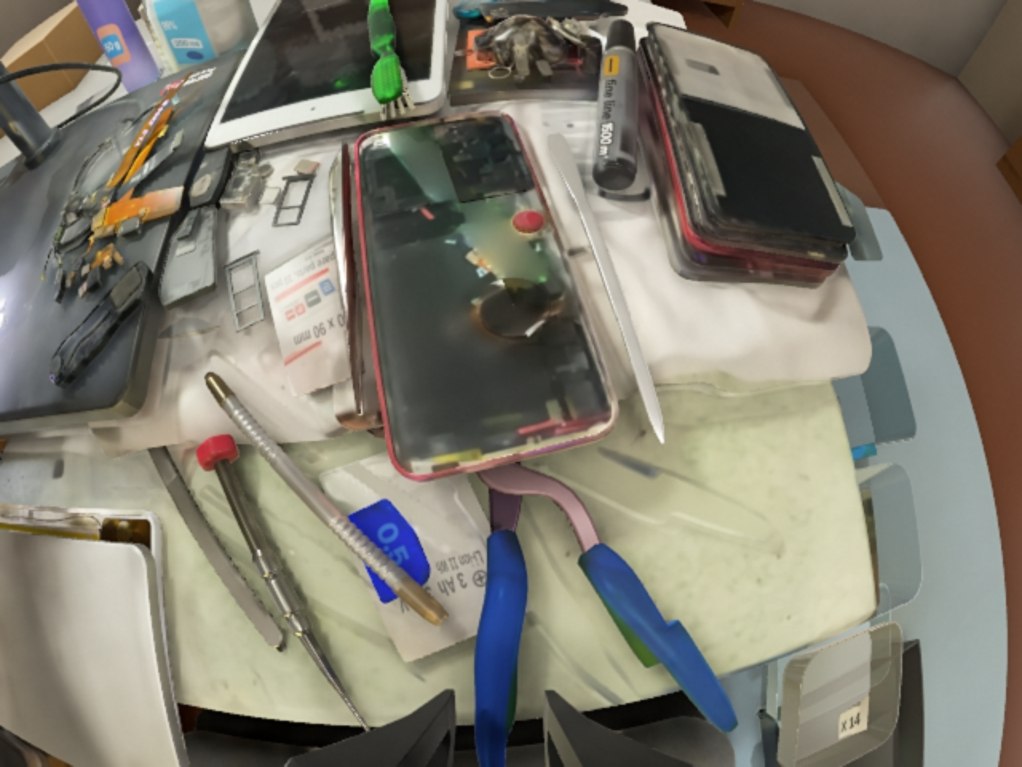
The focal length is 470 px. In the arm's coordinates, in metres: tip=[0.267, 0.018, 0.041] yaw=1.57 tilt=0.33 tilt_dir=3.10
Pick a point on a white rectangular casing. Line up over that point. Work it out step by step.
White rectangular casing: at (59, 516)
Where the gripper would land: (499, 699)
Error right in the picture ≈ -0.222 m
Error up in the picture ≈ 0.043 m
Picture right, in the arm's axes = (cos(yaw), sin(yaw)) = (cos(1.57), sin(1.57)) = (0.001, 1.000)
Picture up, in the arm's axes = (-sin(yaw), cos(yaw)) = (-1.000, 0.001)
Move = error right × picture right + error up × picture up = -0.222 × (0.001, 1.000) + 0.043 × (-1.000, 0.001) = (-0.043, -0.222) m
Goal = tip + move = (0.267, 0.018) + (-0.043, -0.222) = (0.224, -0.204) m
Distance to move = √((-0.043)² + (-0.222)²) = 0.226 m
Lined up to begin with (within 0.02 m)? 0.226 ≥ 0.02, so no
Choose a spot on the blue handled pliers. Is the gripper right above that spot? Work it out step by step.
Blue handled pliers: at (669, 643)
Where the gripper would land: (499, 699)
Error right in the picture ≈ 0.060 m
Error up in the picture ≈ 0.015 m
Picture right, in the arm's axes = (cos(yaw), sin(yaw)) = (cos(1.57), sin(1.57)) = (0.001, 1.000)
Picture up, in the arm's axes = (-sin(yaw), cos(yaw)) = (-1.000, 0.001)
Move = error right × picture right + error up × picture up = 0.060 × (0.001, 1.000) + 0.015 × (-1.000, 0.001) = (-0.015, 0.060) m
Goal = tip + move = (0.267, 0.018) + (-0.015, 0.060) = (0.252, 0.078) m
Distance to move = √((-0.015)² + 0.060²) = 0.062 m
Lined up (within 0.02 m)? 0.062 ≥ 0.02, so no
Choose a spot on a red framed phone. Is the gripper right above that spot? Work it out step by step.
Red framed phone: at (503, 282)
Where the gripper would land: (499, 699)
Error right in the picture ≈ 0.001 m
Error up in the picture ≈ 0.147 m
Picture right, in the arm's axes = (cos(yaw), sin(yaw)) = (cos(1.57), sin(1.57)) = (0.001, 1.000)
Picture up, in the arm's axes = (-sin(yaw), cos(yaw)) = (-1.000, 0.001)
Move = error right × picture right + error up × picture up = 0.001 × (0.001, 1.000) + 0.147 × (-1.000, 0.001) = (-0.147, 0.001) m
Goal = tip + move = (0.267, 0.018) + (-0.147, 0.001) = (0.120, 0.019) m
Distance to move = √((-0.147)² + 0.001²) = 0.147 m
Lined up (within 0.02 m)? 0.147 ≥ 0.02, so no
